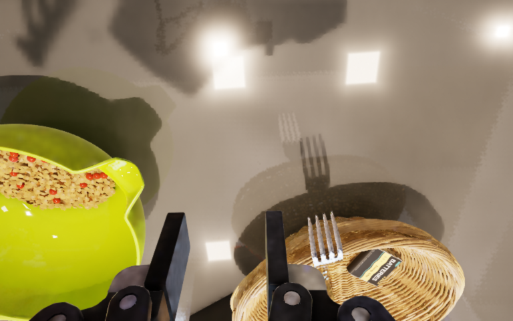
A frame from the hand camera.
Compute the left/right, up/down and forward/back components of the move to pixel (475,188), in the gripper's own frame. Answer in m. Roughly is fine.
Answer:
In the end effector's own frame, reaching pixel (475,188) takes a move of 0.25 m to the right, 0.12 m down and 0.19 m forward.
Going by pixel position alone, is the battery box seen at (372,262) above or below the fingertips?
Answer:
The battery box seen at (372,262) appears below the fingertips in the shot.
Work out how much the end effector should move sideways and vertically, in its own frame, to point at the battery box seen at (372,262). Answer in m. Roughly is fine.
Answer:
Shift 0.13 m to the right and 0.18 m down.
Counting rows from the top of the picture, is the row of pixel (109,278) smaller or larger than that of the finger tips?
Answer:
The row number is larger for pixel (109,278).
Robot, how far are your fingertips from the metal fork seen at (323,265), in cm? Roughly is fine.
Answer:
That's about 16 cm.
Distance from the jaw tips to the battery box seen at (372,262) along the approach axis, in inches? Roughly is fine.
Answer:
About 6 in, forward only.
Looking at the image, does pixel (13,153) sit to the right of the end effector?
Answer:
no
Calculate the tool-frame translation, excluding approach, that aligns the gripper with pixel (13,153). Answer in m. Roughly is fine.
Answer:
Aligning the claw with pixel (13,153) in the gripper frame takes 0.19 m to the left and 0.04 m down.
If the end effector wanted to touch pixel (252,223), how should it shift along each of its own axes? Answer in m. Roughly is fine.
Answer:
The fingertips will meet pixel (252,223) after a gripper-frame move of 0.01 m to the right, 0.16 m down and 0.18 m forward.
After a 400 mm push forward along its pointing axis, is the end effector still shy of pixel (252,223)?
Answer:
no
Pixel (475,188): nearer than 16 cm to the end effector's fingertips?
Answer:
no
